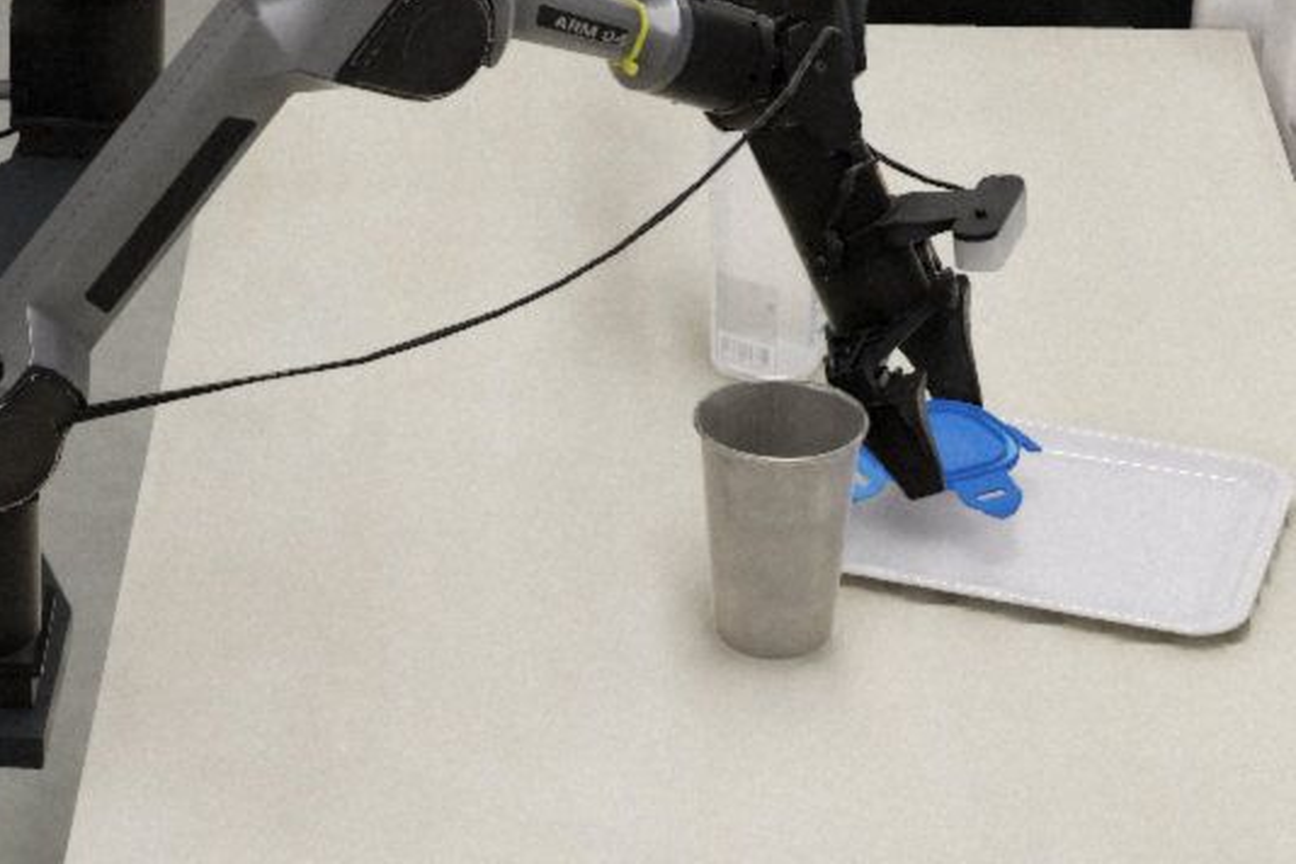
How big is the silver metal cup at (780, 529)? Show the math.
Real size ≈ 14.3 cm
Edges: (780, 376), (780, 659)
Size in the image = 659 - 376 = 283 px
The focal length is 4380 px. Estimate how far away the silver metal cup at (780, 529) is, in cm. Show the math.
Distance from the camera = focal length * real size / size in the image = 4380 * 14.3 / 283 = 221.3 cm
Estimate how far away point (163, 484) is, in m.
2.39
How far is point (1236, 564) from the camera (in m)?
2.31
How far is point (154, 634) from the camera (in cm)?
224.5
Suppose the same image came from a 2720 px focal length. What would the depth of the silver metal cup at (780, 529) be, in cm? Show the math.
Distance from the camera = focal length * real size / size in the image = 2720 * 14.3 / 283 = 137.4 cm
